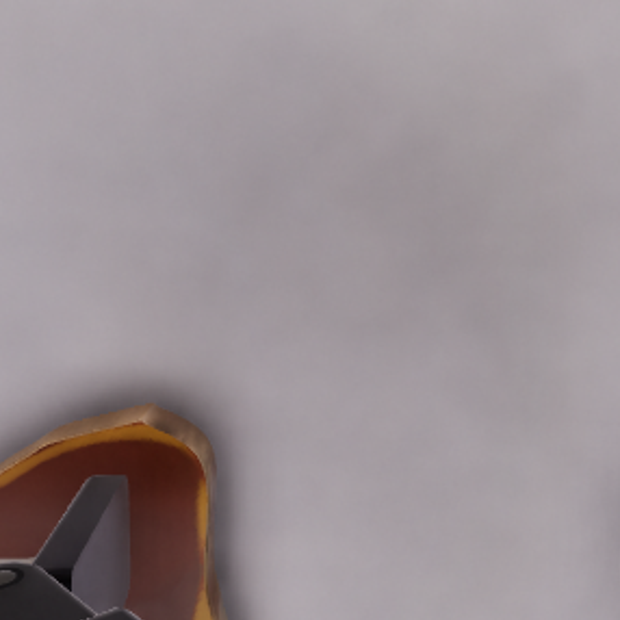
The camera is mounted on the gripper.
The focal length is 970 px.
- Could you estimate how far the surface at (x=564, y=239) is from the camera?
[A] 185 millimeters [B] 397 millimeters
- A
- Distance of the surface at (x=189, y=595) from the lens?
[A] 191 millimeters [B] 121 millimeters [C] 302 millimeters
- A
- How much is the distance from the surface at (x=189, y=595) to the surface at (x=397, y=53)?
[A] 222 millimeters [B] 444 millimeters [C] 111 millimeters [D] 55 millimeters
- C
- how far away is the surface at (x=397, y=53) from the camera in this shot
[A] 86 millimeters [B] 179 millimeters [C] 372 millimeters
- B
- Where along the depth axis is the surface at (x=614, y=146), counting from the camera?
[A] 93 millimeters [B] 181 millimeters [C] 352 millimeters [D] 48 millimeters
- B
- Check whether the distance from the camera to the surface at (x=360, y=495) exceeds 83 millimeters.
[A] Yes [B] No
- A
